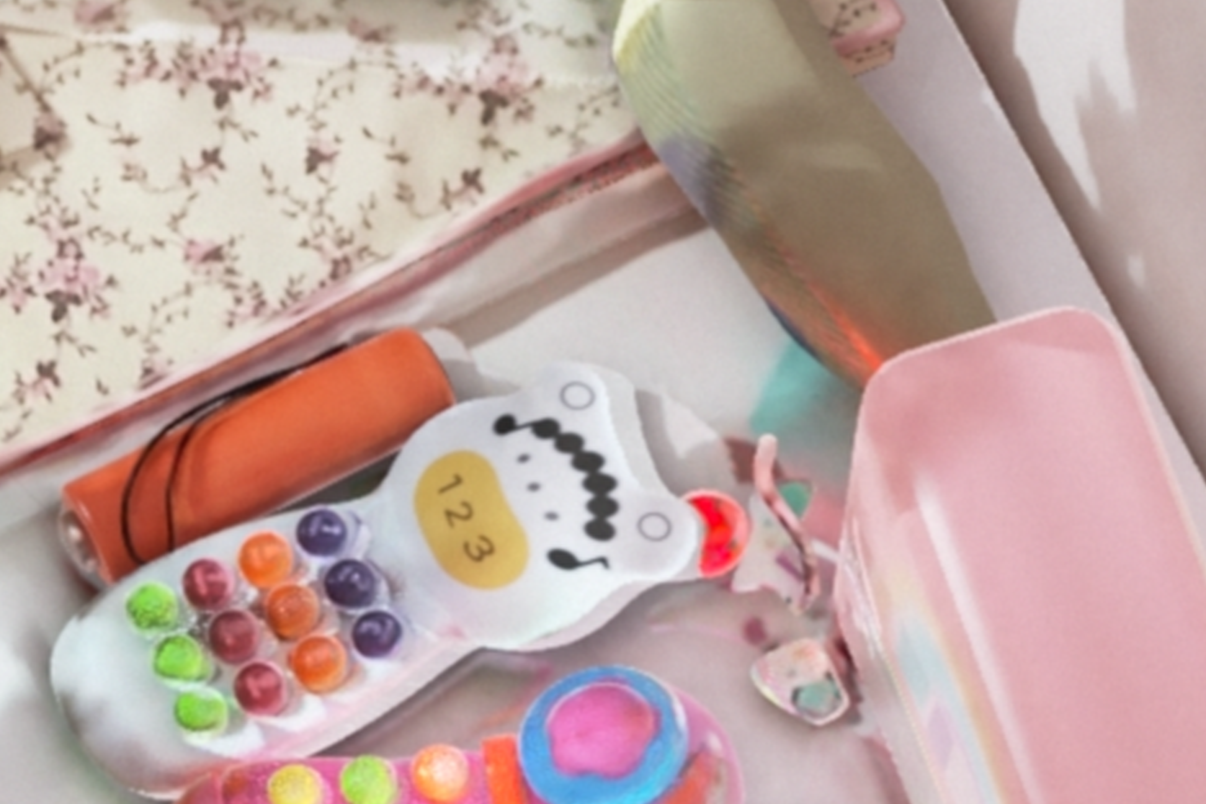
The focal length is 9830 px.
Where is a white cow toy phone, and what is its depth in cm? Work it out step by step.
Pixel: (493, 532)
Edge pixels: (70, 725), (651, 460)
Size in the image = √((651 − 70)² + (725 − 460)²) = 639 px
Actual size ≈ 17.0 cm
Distance = focal length × actual size / size in the image = 9830 × 17.0 / 639 = 261.5 cm
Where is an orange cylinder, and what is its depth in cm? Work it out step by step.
Pixel: (344, 405)
Edge pixels: (66, 543), (437, 357)
Size in the image = √((437 − 66)² + (543 − 357)²) = 415 px
Actual size ≈ 11.1 cm
Distance = focal length × actual size / size in the image = 9830 × 11.1 / 415 = 262.9 cm
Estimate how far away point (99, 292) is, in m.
2.626
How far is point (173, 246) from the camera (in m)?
2.632
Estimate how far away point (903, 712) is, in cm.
253.3
